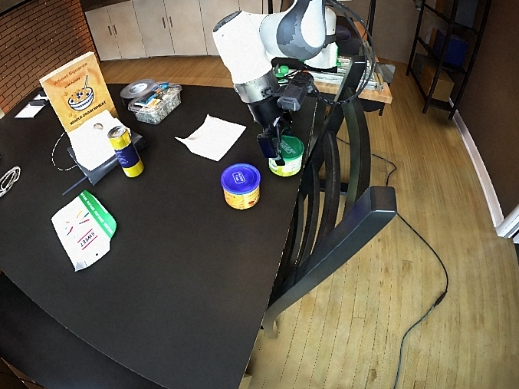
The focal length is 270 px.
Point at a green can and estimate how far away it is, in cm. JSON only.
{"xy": [295, 166], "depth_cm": 63.3}
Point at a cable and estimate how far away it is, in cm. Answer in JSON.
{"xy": [439, 301], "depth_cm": 97.0}
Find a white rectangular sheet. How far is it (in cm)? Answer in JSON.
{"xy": [225, 135], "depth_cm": 79.4}
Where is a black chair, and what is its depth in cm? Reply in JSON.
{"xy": [372, 206], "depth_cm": 24.8}
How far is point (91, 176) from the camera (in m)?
0.681
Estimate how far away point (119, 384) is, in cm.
57.1
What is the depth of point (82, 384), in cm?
55.9
